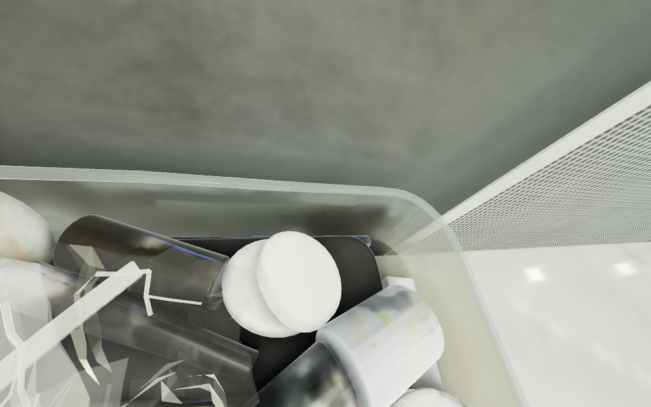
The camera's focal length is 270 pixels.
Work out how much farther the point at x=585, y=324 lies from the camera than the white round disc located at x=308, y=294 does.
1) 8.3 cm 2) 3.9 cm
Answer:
1)
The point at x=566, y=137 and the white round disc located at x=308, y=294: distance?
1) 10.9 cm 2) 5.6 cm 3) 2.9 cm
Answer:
1)
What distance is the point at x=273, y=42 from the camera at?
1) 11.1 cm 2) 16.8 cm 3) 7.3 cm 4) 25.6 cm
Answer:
3)
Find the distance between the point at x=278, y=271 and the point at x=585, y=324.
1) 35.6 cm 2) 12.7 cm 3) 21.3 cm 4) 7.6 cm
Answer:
3)
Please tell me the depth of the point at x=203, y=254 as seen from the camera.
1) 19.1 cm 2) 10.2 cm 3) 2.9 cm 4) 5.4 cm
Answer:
2)
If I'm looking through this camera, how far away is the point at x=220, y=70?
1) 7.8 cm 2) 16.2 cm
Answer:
1)
